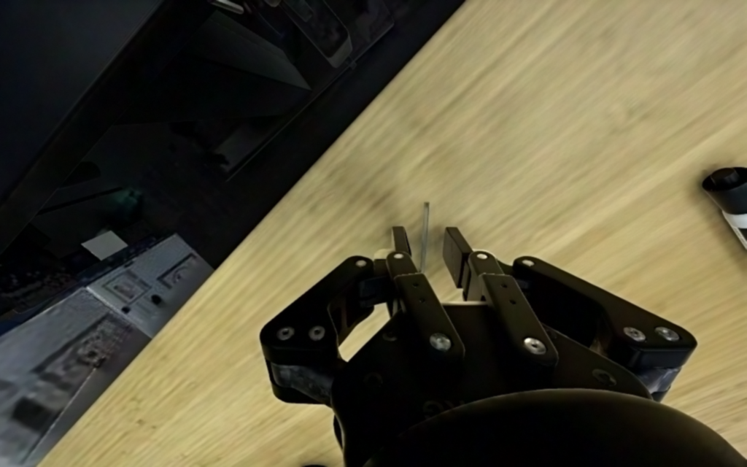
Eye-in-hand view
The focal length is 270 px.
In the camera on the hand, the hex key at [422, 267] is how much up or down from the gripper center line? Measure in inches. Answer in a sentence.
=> According to the wrist camera, the hex key at [422, 267] sits relative to the claw's center line at 1.0 inches down.
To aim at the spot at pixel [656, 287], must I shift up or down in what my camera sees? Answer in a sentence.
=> In the gripper's camera frame, the direction toward the spot at pixel [656, 287] is down.
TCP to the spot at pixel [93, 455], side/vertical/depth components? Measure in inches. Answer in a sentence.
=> Measured from the fingertips in the gripper frame, the spot at pixel [93, 455] lies 13.7 inches left, 10.8 inches down and 0.5 inches forward.
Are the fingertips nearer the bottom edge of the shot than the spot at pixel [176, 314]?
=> No.
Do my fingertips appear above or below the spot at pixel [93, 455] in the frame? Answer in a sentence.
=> In the frame, the fingertips are above the spot at pixel [93, 455].
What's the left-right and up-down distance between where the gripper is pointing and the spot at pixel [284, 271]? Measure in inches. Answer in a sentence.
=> To point right at the spot at pixel [284, 271], I need to shift 3.9 inches left and 1.2 inches down.
